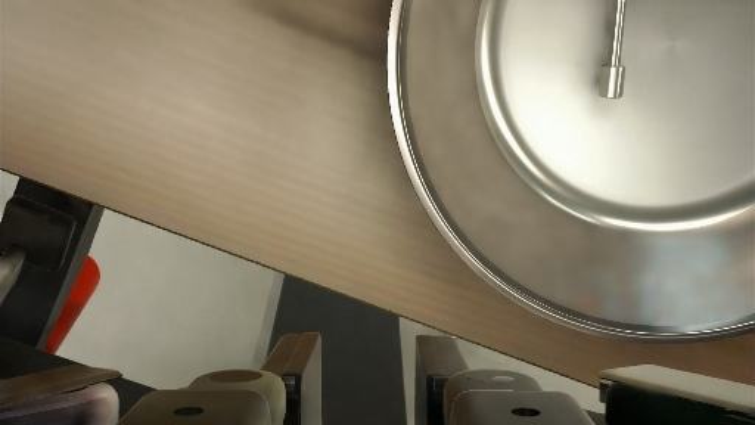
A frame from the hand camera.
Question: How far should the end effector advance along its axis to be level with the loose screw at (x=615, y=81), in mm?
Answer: I'd say 45 mm.

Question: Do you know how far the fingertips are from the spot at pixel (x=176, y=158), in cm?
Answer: Something like 8.9 cm.

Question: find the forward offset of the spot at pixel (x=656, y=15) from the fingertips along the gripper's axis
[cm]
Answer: Still 4.7 cm.

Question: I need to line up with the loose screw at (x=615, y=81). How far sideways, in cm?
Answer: 5.7 cm to the right, roughly.

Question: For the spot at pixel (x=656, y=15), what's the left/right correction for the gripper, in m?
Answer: It's 0.068 m to the right.

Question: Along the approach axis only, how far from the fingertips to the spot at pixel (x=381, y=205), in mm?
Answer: Still 63 mm.

